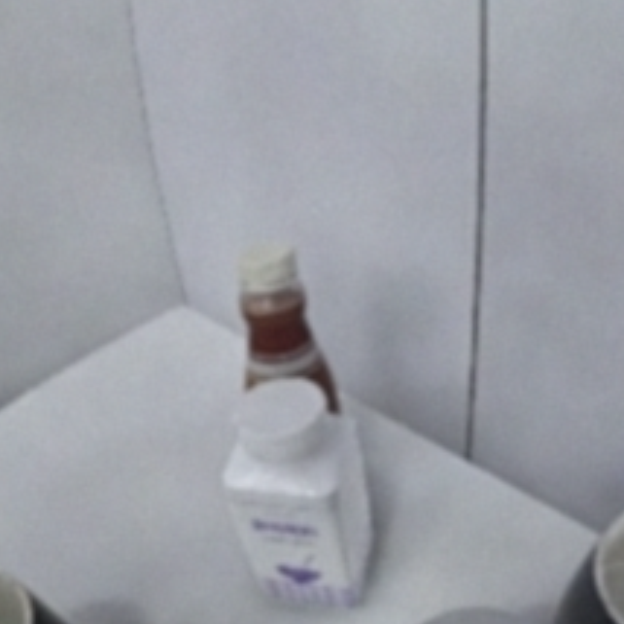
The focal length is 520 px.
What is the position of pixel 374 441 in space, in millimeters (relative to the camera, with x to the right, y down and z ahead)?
(45, 95, 368)

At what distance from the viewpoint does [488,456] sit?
12.46 inches

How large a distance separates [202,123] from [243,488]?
0.34 m

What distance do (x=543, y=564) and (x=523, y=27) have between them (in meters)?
0.28

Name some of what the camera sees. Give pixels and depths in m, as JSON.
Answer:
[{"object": "white yogurt drink bottle", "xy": [290, 502], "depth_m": 0.212}, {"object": "white bottle cap", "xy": [290, 427], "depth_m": 0.206}, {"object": "white-capped bottle", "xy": [272, 269], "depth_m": 0.259}]

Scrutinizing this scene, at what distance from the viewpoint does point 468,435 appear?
0.33 m

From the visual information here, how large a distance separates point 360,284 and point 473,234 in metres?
0.11

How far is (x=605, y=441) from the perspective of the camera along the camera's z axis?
238mm

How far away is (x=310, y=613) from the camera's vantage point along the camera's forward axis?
9.88 inches

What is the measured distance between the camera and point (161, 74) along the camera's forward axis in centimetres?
46.2

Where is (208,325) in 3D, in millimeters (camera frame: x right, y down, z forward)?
(-115, 12, 570)

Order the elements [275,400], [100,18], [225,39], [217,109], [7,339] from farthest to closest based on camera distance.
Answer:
[7,339], [100,18], [217,109], [225,39], [275,400]

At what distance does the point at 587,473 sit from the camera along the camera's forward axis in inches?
10.02

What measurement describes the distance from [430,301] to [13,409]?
0.45m

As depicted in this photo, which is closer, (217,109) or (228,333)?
(217,109)

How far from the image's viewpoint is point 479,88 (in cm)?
22.5

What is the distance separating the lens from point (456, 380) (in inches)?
12.38

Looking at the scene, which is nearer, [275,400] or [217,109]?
[275,400]
